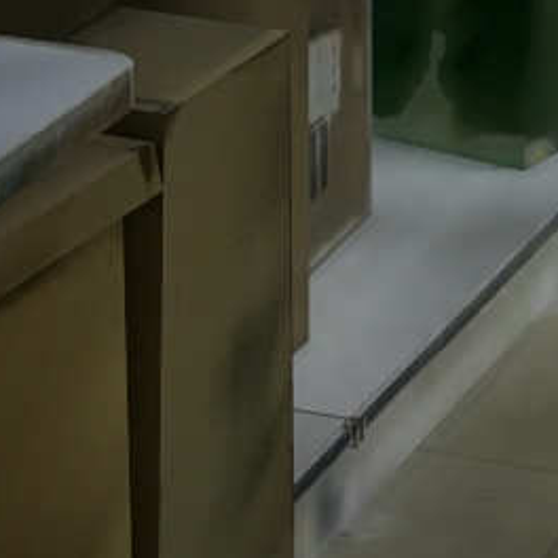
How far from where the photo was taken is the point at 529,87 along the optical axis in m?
3.332

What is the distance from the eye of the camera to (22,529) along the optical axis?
2113 millimetres

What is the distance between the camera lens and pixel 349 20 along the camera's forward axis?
312.2 centimetres

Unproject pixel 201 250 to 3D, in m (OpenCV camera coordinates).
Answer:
(-0.052, -0.019, 2.289)

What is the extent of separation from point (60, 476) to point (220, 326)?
230mm

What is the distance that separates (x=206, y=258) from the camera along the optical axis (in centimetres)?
229.8

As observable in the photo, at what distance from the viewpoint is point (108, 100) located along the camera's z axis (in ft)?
5.444

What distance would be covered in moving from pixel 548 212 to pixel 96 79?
5.364ft

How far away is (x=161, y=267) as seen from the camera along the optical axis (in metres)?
2.236

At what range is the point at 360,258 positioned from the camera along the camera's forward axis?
314.5cm

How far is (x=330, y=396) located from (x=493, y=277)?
12.97 inches

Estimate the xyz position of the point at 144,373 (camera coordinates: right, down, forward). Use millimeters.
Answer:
(-90, 63, 2272)

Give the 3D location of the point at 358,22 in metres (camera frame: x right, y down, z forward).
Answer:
(0.074, -0.240, 3.146)

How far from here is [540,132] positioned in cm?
337.2

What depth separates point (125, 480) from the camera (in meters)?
2.261
